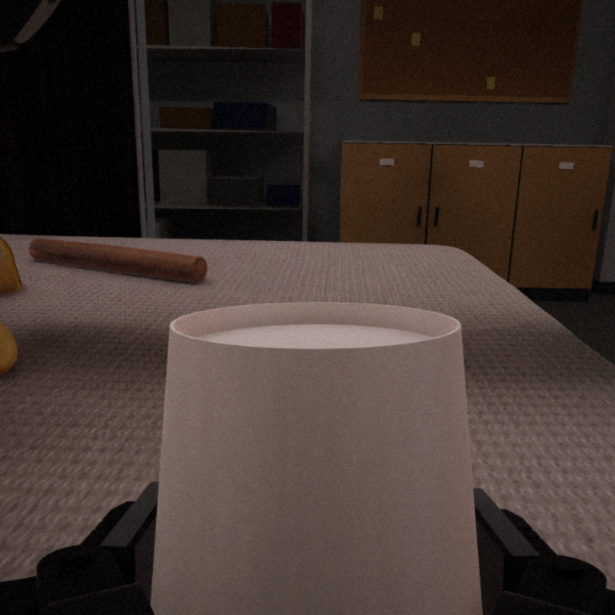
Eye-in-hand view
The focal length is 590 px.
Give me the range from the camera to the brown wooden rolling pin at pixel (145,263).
61.1cm
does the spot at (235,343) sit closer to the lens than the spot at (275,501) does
no
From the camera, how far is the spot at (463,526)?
9.6cm
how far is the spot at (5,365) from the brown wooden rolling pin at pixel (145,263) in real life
27.2cm
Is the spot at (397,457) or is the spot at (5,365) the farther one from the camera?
the spot at (5,365)
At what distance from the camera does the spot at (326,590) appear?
8.4cm
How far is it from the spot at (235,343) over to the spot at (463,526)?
5.1cm
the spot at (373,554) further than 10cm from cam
no
